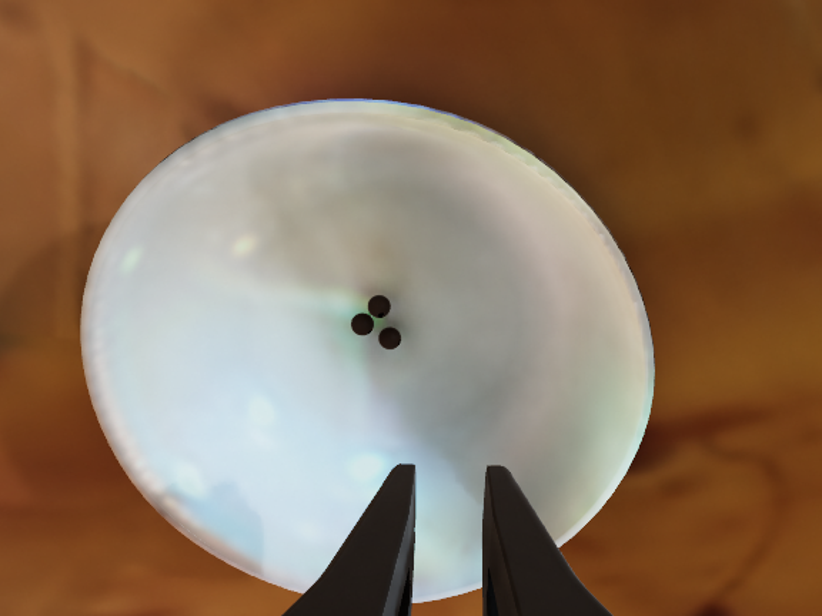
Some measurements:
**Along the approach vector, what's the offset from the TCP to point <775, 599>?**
~55 mm.

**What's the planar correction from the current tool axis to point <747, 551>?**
Right 83 mm, then down 81 mm.

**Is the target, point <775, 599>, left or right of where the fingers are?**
Right.

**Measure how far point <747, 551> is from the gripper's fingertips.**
~130 mm.

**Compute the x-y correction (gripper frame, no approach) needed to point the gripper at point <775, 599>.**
Right 94 mm, then down 98 mm.

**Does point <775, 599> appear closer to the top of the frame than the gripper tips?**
No.

